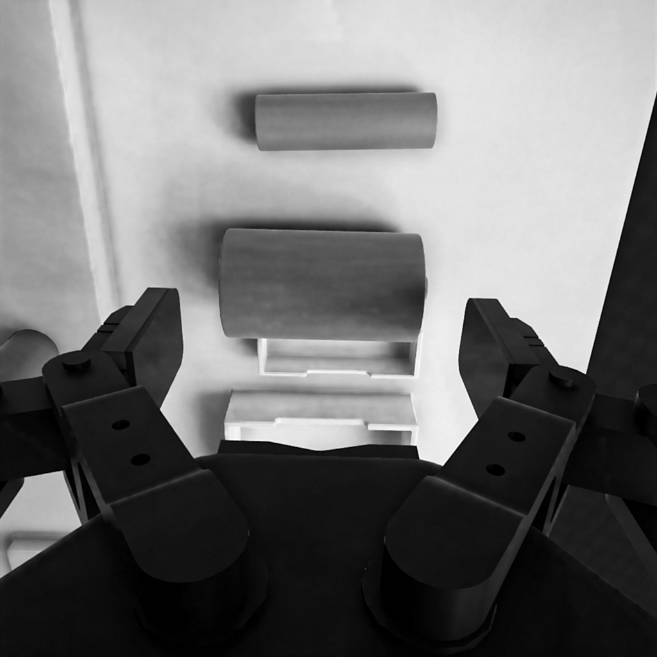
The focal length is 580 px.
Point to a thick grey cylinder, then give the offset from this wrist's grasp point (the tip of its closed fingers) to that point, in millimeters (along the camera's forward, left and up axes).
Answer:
(350, 299), offset (7, -8, 7)

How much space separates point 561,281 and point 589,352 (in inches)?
1.21

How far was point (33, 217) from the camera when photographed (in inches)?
6.74

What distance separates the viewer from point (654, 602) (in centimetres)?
27.1

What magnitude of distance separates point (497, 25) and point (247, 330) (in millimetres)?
110

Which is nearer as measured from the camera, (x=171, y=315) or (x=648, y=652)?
(x=648, y=652)

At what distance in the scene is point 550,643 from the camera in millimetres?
61

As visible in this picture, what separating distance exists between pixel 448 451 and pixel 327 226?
0.330 feet

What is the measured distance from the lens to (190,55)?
165 mm

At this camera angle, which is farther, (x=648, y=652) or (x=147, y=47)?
(x=147, y=47)

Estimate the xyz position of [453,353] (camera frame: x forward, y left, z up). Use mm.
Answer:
(206, -44, -9)

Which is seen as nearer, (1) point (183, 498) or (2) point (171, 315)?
(1) point (183, 498)

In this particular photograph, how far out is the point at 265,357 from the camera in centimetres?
20.3

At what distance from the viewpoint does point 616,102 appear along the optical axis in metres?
0.170

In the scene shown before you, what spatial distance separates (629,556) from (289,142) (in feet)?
0.762

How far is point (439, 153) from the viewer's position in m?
0.176

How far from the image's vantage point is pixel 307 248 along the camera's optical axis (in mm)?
163

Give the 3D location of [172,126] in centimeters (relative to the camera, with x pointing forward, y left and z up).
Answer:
(17.3, 4.6, 6.0)

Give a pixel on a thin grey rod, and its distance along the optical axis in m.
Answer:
(362, 114), 0.157 m
